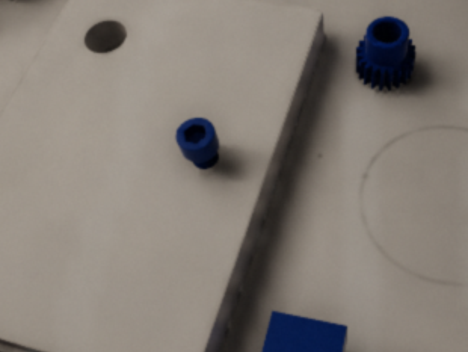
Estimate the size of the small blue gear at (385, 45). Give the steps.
True span ≈ 2.5 cm
Endpoints: (385, 16), (385, 86)
Apparent span = 86 - 16 = 70 px
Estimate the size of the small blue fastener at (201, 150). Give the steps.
True span ≈ 1.8 cm
Endpoints: (189, 119), (208, 168)
Apparent span = sqrt((208 - 189)^2 + (168 - 119)^2) = 53 px
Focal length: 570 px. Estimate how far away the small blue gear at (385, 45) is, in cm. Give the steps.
Depth = focal length * true span / apparent span = 570 * 2.5 / 70 = 20.4 cm
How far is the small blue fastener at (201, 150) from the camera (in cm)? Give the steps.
Depth = focal length * true span / apparent span = 570 * 1.8 / 53 = 19.4 cm
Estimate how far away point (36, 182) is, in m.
0.198
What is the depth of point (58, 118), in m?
0.210
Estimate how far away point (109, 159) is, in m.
0.200
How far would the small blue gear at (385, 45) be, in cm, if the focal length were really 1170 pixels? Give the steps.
Depth = focal length * true span / apparent span = 1170 * 2.5 / 70 = 41.8 cm
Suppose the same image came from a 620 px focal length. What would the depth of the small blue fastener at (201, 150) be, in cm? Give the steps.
Depth = focal length * true span / apparent span = 620 * 1.8 / 53 = 21.1 cm
